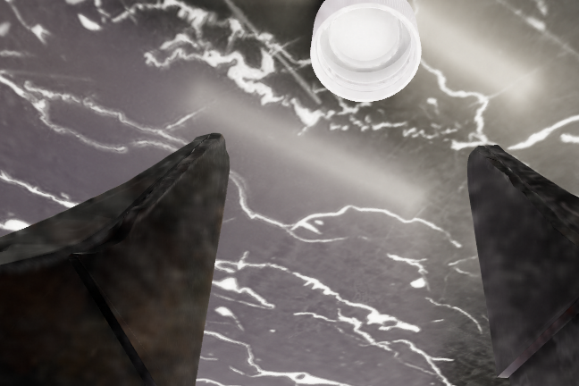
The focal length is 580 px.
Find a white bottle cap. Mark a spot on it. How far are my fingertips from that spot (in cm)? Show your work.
Where the fingertips would meet: pixel (346, 132), depth: about 13.7 cm
White bottle cap: pixel (357, 46), depth: about 17.3 cm
Ahead = object depth - fingertip depth = 17.3 - 13.7 = 3.6 cm
Right of the fingertips: about 0.4 cm
Down from the fingertips: about -3.0 cm
Total distance = sqrt(ahead^2 + right^2 + down^2) = sqrt(3.6^2 + 0.4^2 + (-3.0)^2) = 4.7 cm
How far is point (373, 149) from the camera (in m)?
0.202
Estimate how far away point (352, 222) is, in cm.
22.7
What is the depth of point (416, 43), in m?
0.156
